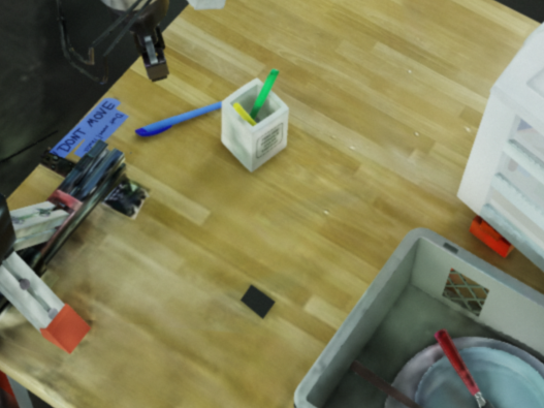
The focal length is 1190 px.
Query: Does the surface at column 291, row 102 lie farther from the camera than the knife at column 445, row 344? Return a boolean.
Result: true
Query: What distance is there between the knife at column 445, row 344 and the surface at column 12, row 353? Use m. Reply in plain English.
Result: Approximately 0.55 m.
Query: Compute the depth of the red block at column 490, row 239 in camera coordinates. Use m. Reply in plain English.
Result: The red block at column 490, row 239 sits about 1.61 m away.
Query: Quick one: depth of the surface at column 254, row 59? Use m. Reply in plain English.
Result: Close to 1.78 m.
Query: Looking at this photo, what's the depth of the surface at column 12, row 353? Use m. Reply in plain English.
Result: 1.53 m.
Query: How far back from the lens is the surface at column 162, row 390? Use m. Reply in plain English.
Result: The depth is 1.51 m.
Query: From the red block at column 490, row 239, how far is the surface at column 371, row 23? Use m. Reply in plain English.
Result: Approximately 0.41 m.
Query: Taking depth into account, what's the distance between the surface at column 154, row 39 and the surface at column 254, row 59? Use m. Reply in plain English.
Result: About 0.34 m, straight-line.
